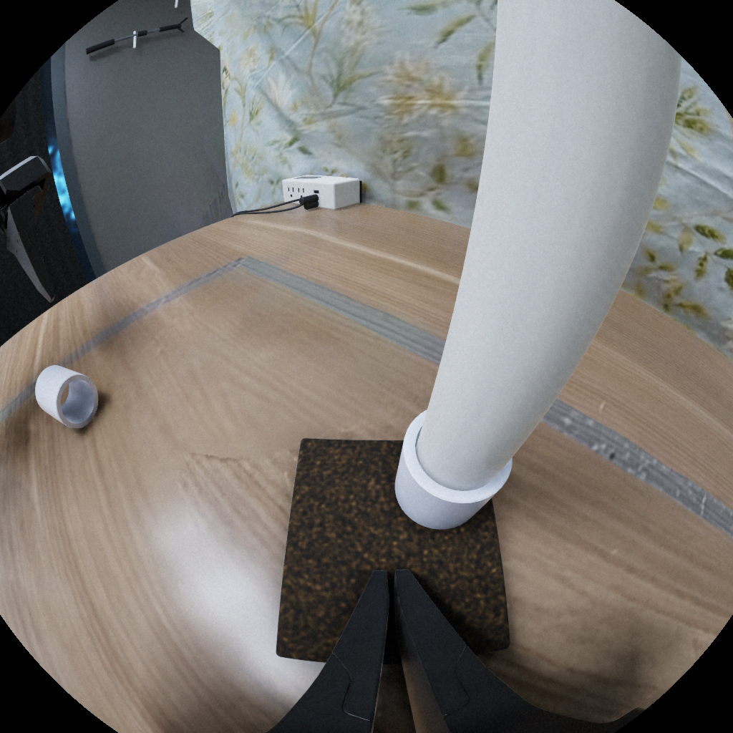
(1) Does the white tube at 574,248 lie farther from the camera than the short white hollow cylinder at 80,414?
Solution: nope
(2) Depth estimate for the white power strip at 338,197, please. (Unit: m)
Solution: 0.419
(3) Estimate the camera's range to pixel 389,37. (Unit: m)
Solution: 0.205
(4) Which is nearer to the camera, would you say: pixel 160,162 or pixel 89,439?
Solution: pixel 89,439
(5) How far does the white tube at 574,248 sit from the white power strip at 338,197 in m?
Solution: 0.467
